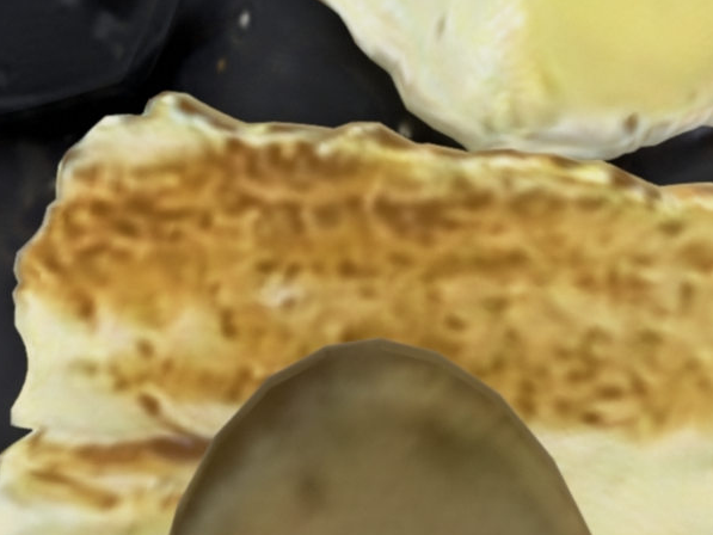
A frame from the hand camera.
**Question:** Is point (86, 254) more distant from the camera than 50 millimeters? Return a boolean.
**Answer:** true

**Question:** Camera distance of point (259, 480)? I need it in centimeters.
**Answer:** 7.1 centimeters

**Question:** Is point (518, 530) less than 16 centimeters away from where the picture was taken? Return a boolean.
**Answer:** true

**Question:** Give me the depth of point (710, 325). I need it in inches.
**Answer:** 3.9 inches

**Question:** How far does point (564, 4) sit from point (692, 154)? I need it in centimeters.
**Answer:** 5.2 centimeters

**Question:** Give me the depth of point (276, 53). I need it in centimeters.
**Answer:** 13.8 centimeters

